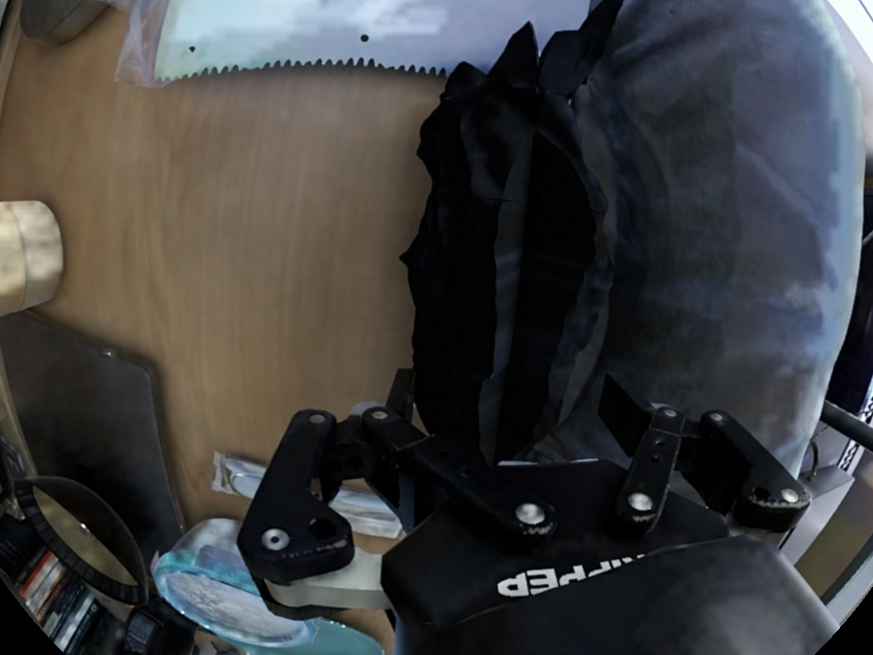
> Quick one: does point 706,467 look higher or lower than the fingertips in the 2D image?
Lower.
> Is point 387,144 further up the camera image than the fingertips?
Yes.
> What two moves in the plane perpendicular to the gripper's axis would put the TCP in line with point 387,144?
Left: 2.6 in / up: 4.7 in.
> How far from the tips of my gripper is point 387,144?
6.1 in.
